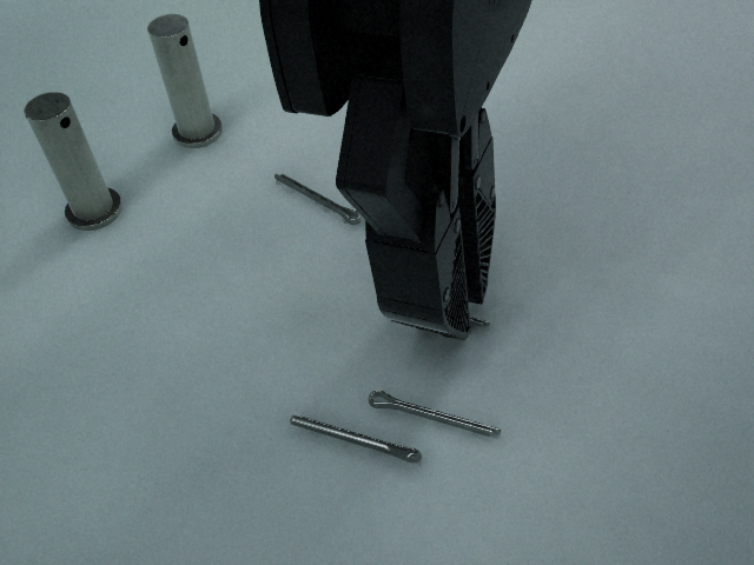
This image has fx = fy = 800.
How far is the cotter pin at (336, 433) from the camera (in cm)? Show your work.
True size ≈ 5.4 cm
Edges: (289, 420), (421, 458)
Apparent size = √((421 - 289)² + (458 - 420)²) = 137 px
Depth = focal length · true size / apparent size = 800 · 5.4 / 137 = 31.5 cm
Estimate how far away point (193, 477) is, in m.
0.301
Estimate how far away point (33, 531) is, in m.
0.290
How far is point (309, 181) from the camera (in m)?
0.399
